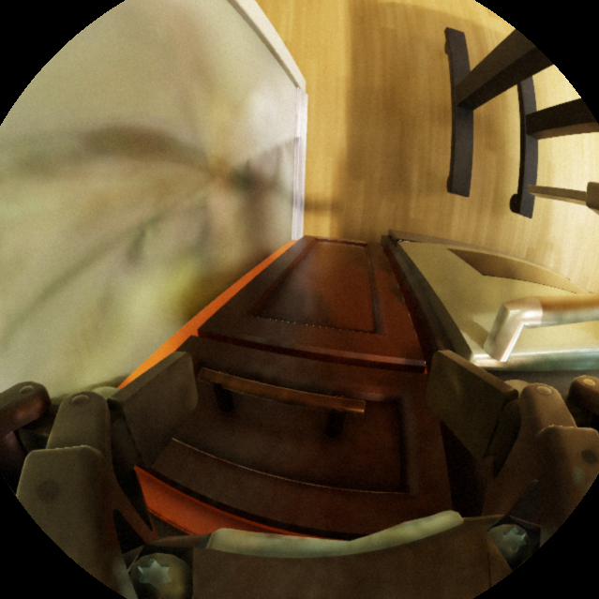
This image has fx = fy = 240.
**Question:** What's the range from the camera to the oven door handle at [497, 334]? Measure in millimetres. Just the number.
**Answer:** 150

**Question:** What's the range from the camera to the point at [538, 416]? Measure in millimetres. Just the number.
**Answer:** 24

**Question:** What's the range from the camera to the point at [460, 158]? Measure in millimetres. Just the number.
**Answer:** 528

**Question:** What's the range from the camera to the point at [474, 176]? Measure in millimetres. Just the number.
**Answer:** 619

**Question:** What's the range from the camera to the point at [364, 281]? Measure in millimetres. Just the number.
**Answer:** 412

